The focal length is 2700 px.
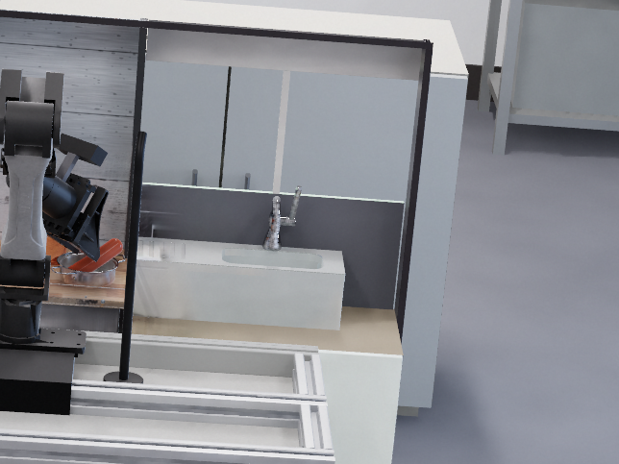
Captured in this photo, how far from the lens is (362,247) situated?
446.4 cm

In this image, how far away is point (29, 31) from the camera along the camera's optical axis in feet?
14.139

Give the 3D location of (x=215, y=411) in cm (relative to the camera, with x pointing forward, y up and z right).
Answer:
(391.5, -26.1, -13.6)

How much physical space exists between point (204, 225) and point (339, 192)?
605 mm

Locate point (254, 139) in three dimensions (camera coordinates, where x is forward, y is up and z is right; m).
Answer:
(4.957, 0.169, -0.101)

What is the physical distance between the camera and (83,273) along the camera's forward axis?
423.1cm

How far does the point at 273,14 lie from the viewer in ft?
17.188

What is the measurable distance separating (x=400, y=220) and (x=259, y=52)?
0.370 m

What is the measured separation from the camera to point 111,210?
4.413 m

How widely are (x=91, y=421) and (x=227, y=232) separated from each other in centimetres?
65.3

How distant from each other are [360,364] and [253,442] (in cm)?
47.6

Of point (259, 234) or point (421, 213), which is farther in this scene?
point (421, 213)

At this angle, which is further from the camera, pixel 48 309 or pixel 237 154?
pixel 237 154

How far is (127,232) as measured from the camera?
14.369 feet

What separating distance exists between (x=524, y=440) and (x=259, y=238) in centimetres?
93.7

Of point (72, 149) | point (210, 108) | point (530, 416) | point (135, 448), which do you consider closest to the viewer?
point (135, 448)

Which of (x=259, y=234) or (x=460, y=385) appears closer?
(x=259, y=234)

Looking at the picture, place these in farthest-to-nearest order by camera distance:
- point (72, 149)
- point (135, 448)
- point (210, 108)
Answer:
1. point (210, 108)
2. point (72, 149)
3. point (135, 448)

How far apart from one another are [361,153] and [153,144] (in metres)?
0.384

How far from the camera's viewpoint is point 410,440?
5.100 meters

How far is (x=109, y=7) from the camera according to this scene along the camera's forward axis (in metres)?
5.184

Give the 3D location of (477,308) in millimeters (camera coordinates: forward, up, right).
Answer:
(5812, -165, 361)

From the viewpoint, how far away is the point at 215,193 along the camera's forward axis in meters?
4.423
